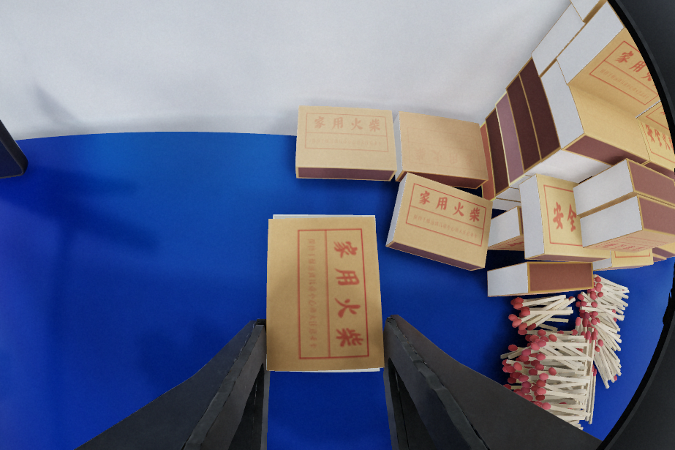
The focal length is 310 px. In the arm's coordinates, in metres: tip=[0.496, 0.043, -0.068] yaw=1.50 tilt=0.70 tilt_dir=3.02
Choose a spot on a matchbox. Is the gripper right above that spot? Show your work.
Matchbox: pixel (608, 131)
Where the gripper would land: (323, 331)
Error right in the image ~ 0.108 m
Error up in the image ~ 0.062 m
Image right, in the arm's axes = (cos(yaw), sin(yaw)) = (cos(1.50), sin(1.50)) = (0.071, 0.997)
Image up, in the arm's axes = (-sin(yaw), cos(yaw)) = (-0.997, 0.071)
Move = error right * image right + error up * image up = 0.108 * (0.071, 0.997) + 0.062 * (-0.997, 0.071) = (-0.054, 0.112) m
Target = tip + move = (0.496, 0.043) + (-0.054, 0.112) = (0.442, 0.155) m
Distance to move = sqrt((-0.054)**2 + 0.112**2) = 0.124 m
Lined up (within 0.02 m)? 0.124 >= 0.02, so no
